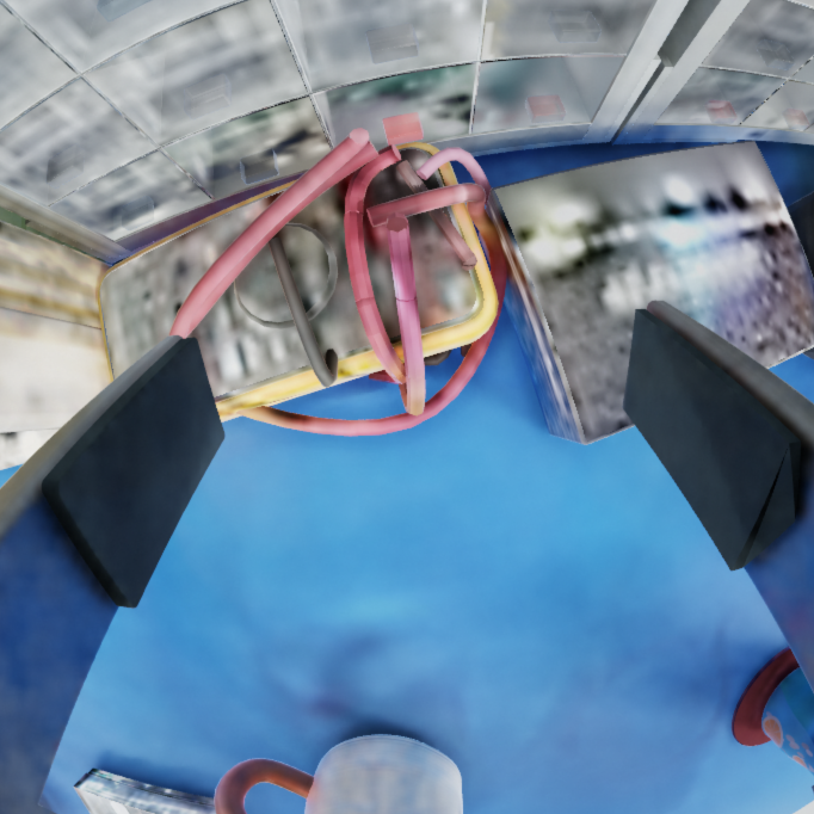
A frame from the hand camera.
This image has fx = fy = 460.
Input: Along the gripper's pointing direction, how far is the fingertip plane from the point at (556, 375), in centimetres? Answer in a sentence.
Output: Looking down the gripper's axis, the fingertips are behind the point at (556, 375) by 7.4 cm.
Input: Using the camera on the wrist, should the hand be nudged up or down to point right at the point at (556, 375)? Answer in a sentence.
Output: For the fingers to point right at the point at (556, 375), the wrist-cam view says move down.
Input: Before approaching the multimeter @ (450, 233), how far must I move horizontally and vertically to be lined up, in centimetres? Answer in a sentence.
Output: The lateral and vertical move bringing the gripper in line with the multimeter @ (450, 233) is 1.3 cm to the right and 1.0 cm up.
